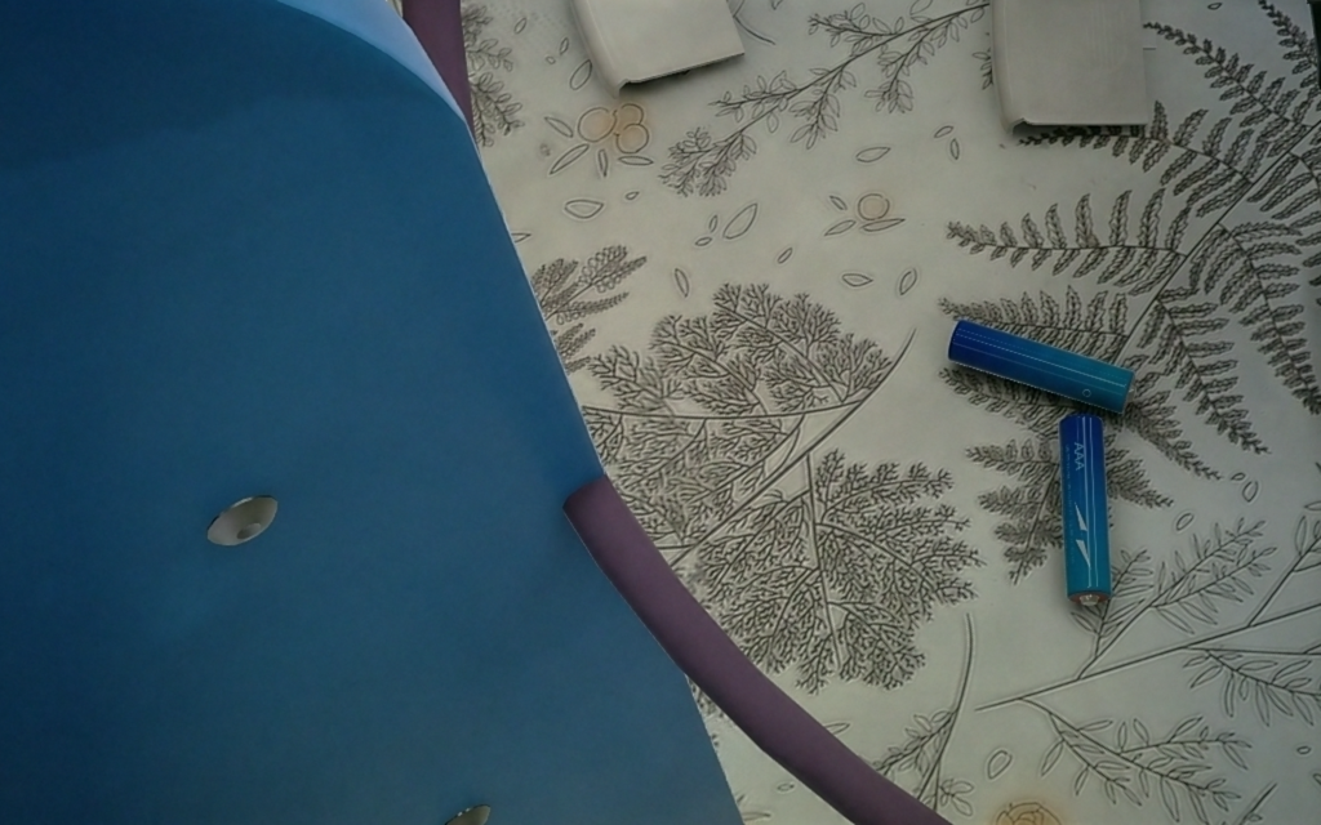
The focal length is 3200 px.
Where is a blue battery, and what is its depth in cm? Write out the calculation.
Pixel: (1092, 591)
Endpoints: (1080, 414), (1089, 605)
Apparent size = √((1089 − 1080)² + (605 − 414)²) = 191 px
True size ≈ 4.5 cm
Distance from the camera = focal length × true size ÷ apparent size = 3200 × 4.5 ÷ 191 = 75.4 cm
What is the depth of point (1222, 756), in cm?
71.3
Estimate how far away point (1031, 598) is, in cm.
73.1
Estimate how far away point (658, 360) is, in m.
0.763
